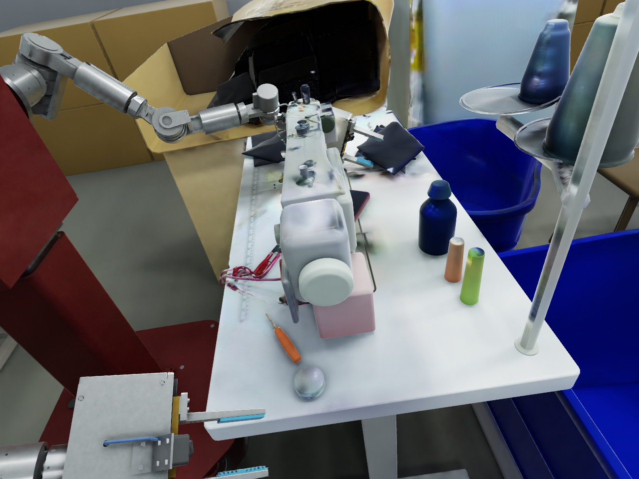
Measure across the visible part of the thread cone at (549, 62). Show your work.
Real size ≈ 5.3 cm
Edges: (530, 55), (569, 70)
Apparent size = √((569 − 530)² + (70 − 55)²) = 42 px
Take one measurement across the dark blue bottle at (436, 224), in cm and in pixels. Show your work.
Real size ≈ 15.0 cm
Edges: (434, 255), (441, 179)
Apparent size = √((441 − 434)² + (255 − 179)²) = 76 px
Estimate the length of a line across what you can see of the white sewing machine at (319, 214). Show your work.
Real size ≈ 11.3 cm
Edges: (280, 224), (352, 207)
Apparent size = √((352 − 280)² + (224 − 207)²) = 74 px
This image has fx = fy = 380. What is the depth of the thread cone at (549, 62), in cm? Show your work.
Distance from the camera = focal length × real size / apparent size = 380 × 5.3 / 42 = 48.0 cm
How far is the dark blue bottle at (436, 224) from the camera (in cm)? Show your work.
Distance from the camera = focal length × real size / apparent size = 380 × 15.0 / 76 = 75.0 cm
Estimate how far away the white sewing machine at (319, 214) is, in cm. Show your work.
Distance from the camera = focal length × real size / apparent size = 380 × 11.3 / 74 = 58.0 cm
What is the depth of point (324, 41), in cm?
145.2
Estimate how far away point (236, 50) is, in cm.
171.0
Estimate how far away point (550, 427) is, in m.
0.72
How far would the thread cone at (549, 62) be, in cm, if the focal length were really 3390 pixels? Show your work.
Distance from the camera = focal length × real size / apparent size = 3390 × 5.3 / 42 = 427.8 cm
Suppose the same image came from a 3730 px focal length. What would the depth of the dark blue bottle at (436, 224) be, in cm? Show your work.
Distance from the camera = focal length × real size / apparent size = 3730 × 15.0 / 76 = 736.2 cm
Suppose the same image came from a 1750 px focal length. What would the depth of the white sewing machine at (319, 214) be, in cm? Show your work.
Distance from the camera = focal length × real size / apparent size = 1750 × 11.3 / 74 = 267.2 cm
